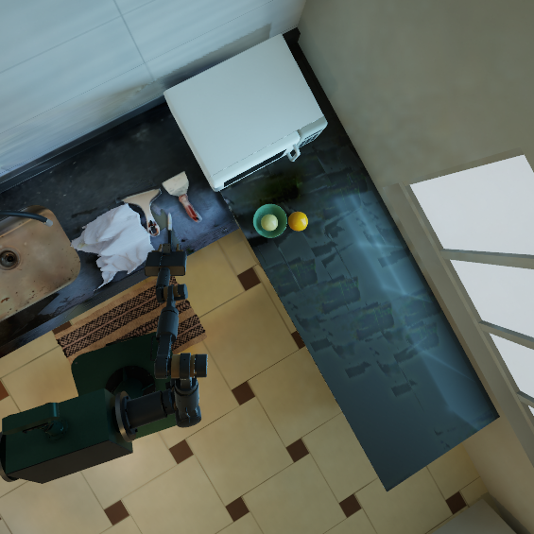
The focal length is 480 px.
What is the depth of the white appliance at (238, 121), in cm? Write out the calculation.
True span ≈ 46.3 cm
Opposite edges: (189, 146), (308, 86)
Apparent span = √((308 - 189)² + (146 - 86)²) = 133 px
Depth = focal length × true span / apparent span = 480 × 46.3 / 133 = 167.1 cm
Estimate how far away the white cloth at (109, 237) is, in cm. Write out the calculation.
True span ≈ 24.1 cm
Opposite edges: (97, 218), (131, 272)
Apparent span = √((131 - 97)² + (272 - 218)²) = 64 px
Depth = focal length × true span / apparent span = 480 × 24.1 / 64 = 180.8 cm
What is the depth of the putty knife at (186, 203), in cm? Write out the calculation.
True span ≈ 20.5 cm
Opposite edges: (172, 176), (197, 222)
Apparent span = √((197 - 172)² + (222 - 176)²) = 52 px
Depth = focal length × true span / apparent span = 480 × 20.5 / 52 = 189.2 cm
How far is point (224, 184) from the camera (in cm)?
174.3
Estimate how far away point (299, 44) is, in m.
1.95
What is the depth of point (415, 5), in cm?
109.3
